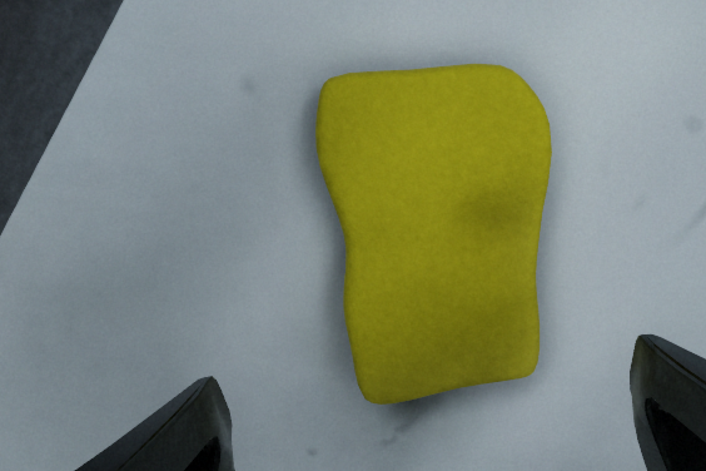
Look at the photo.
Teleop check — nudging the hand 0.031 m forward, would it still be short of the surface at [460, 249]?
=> Yep
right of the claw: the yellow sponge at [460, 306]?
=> Yep
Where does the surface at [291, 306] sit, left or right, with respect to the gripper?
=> Hmm, left.
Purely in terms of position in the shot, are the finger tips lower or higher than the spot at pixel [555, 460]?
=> In the shot, the finger tips appear higher than the spot at pixel [555, 460].
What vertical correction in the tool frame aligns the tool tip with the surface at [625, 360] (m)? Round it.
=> Go 0.04 m down.
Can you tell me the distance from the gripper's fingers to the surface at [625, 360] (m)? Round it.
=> It's 0.10 m.
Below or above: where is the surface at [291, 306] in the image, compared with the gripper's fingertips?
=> In the image, the surface at [291, 306] is above the gripper's fingertips.
